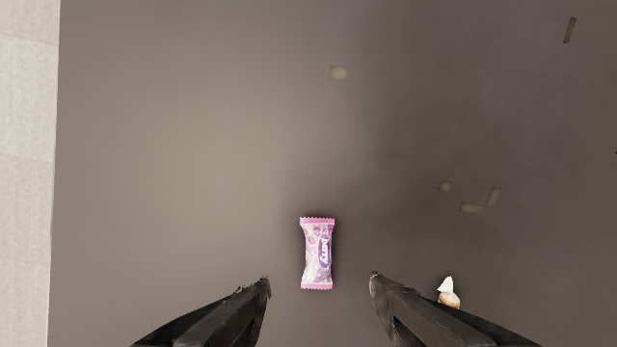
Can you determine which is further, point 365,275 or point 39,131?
point 39,131

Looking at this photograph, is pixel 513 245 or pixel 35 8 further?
pixel 35 8

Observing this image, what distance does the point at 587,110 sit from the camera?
6.09 inches

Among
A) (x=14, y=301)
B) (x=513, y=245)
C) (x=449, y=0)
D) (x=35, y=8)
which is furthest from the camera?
(x=14, y=301)

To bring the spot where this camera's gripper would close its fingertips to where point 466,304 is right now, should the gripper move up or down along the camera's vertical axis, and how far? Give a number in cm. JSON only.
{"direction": "down", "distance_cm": 4.9}

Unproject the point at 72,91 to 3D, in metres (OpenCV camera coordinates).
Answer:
(-0.180, -0.063, 0.157)

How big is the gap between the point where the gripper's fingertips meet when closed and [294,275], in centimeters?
5.8

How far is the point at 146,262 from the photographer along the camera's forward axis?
0.175 metres

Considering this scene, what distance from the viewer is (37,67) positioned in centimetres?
86.2

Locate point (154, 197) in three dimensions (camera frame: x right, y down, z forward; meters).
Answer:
(-0.125, 0.019, 0.167)

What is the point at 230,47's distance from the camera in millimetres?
151

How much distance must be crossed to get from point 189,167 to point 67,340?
201 millimetres

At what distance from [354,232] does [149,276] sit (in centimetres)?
17.8

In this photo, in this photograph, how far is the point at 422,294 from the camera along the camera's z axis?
176 mm

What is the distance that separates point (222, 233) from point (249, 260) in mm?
32

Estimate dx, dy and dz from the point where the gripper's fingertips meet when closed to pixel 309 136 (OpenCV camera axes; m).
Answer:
(-0.008, -0.093, 0.034)

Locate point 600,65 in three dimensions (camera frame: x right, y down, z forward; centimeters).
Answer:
(21.3, -7.9, 15.0)

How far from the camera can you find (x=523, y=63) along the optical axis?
15.1cm

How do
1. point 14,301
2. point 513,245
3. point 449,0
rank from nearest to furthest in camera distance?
1. point 449,0
2. point 513,245
3. point 14,301

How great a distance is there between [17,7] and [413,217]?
159.2 centimetres

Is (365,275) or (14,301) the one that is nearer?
(365,275)

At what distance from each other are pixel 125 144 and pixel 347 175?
176 millimetres

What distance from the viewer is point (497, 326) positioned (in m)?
0.066

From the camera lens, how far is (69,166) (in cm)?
16.4

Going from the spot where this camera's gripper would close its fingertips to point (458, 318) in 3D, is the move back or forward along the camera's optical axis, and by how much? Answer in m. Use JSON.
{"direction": "back", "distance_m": 0.054}

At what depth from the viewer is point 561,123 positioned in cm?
15.6

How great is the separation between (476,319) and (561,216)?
0.175m
